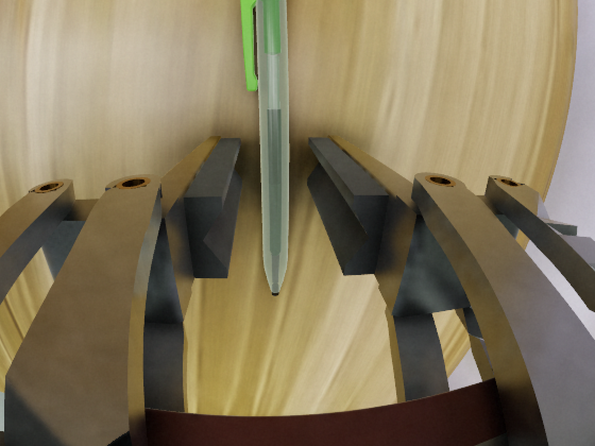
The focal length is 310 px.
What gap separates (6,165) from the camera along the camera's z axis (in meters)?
0.09

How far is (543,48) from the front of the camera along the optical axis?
0.12m

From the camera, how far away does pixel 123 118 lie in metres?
0.10

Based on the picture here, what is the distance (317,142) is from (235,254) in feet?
0.20

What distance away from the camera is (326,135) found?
12.1 centimetres

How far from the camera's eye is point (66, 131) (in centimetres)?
9.4

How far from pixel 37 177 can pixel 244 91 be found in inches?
3.80

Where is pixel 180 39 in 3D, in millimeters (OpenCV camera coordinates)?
(-40, -66, 92)

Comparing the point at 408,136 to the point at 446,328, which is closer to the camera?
the point at 408,136

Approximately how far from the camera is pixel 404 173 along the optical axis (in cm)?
13.8

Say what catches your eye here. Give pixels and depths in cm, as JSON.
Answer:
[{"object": "green ballpoint pen", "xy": [272, 88], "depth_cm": 9.8}]

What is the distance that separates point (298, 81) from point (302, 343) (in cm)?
14.0

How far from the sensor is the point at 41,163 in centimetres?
9.6

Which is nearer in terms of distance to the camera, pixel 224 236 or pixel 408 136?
pixel 224 236

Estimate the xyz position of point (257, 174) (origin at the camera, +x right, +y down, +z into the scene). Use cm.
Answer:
(-1.6, -1.9, 12.2)

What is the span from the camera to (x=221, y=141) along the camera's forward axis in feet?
0.34

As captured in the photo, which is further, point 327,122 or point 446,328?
point 446,328

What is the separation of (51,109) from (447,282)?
141mm
